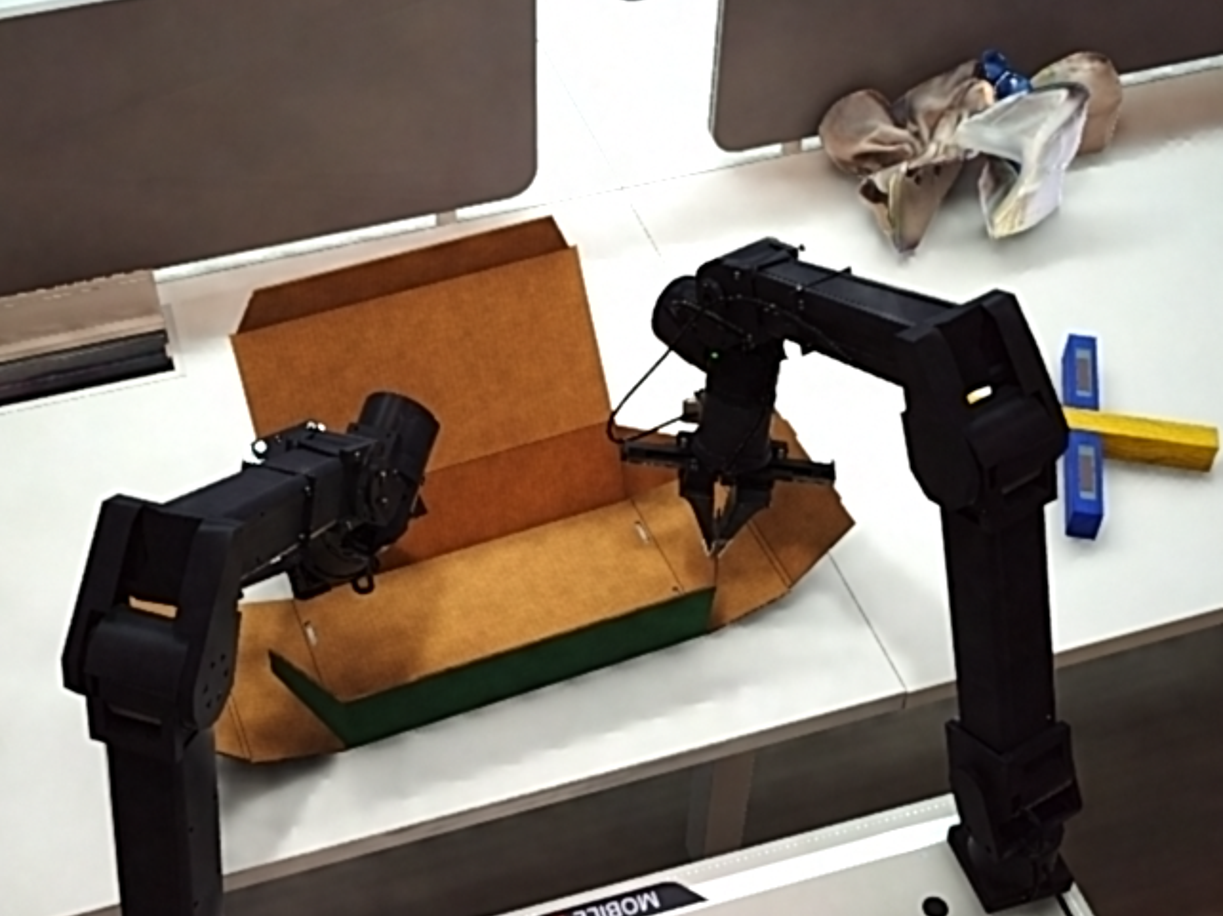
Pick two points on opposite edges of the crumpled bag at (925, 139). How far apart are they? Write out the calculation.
Actual size: about 16.4 cm
Endpoints: (859, 187), (992, 93)
Size in the image = sqrt((992 - 859)^2 + (187 - 93)^2) = 163 px
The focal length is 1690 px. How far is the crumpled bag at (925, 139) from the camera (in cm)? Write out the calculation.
Depth = focal length * actual size / size in the image = 1690 * 16.4 / 163 = 170.0 cm
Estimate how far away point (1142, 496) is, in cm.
151.2
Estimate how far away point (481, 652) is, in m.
1.40
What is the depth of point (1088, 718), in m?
2.23
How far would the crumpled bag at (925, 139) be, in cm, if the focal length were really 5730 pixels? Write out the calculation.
Depth = focal length * actual size / size in the image = 5730 * 16.4 / 163 = 576.5 cm
